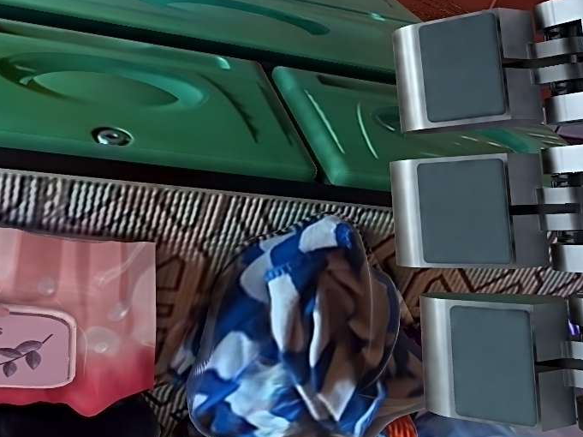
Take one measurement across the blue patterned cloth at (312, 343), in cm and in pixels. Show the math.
Real size ≈ 16.6 cm
Endpoints: (185, 392), (407, 307)
Apparent size = √((407 - 185)² + (392 - 307)²) = 238 px
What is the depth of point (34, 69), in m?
0.46
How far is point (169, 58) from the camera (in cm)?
51.1
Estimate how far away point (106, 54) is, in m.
0.49
